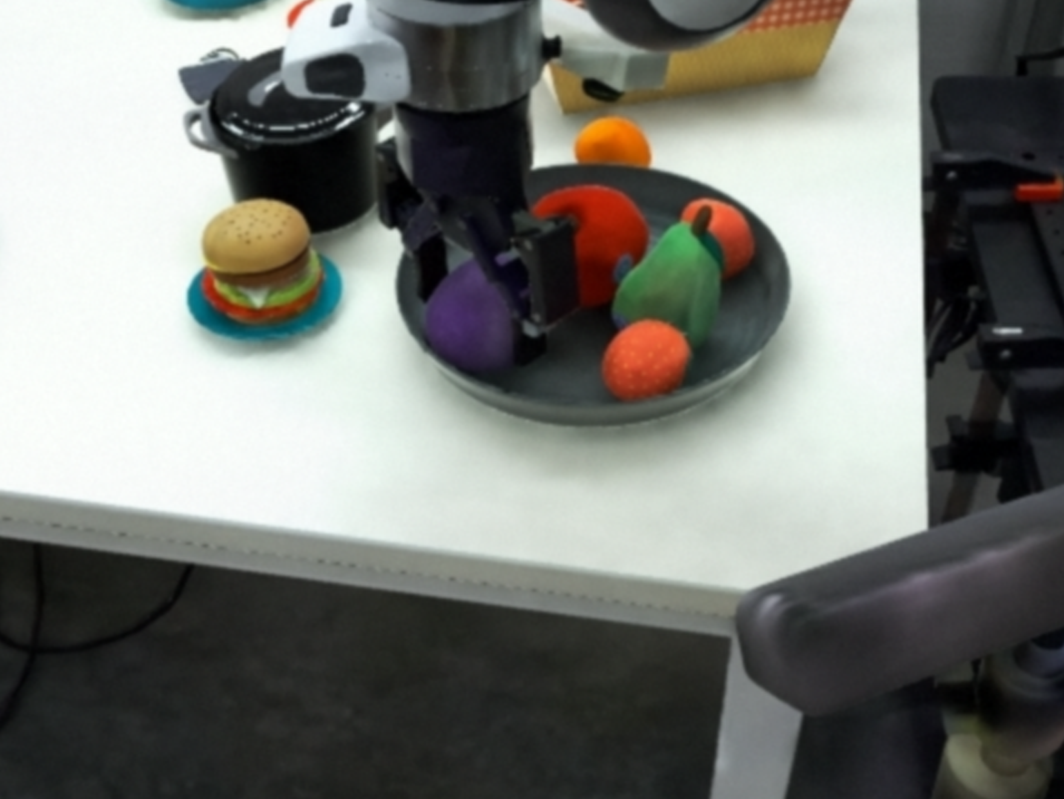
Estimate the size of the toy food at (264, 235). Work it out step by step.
Real span: about 6.6 cm
Edge pixels: (203, 235), (310, 235)
Span in pixels = 310 - 203 = 107 px
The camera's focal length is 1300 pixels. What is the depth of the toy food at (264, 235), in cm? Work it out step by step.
Distance = focal length * real span / span in pixels = 1300 * 6.6 / 107 = 80.2 cm
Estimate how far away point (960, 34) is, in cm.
192.2
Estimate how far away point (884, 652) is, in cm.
34.4
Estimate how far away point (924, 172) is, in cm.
209.2
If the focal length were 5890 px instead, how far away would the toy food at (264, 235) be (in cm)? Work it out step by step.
Distance = focal length * real span / span in pixels = 5890 * 6.6 / 107 = 363.3 cm
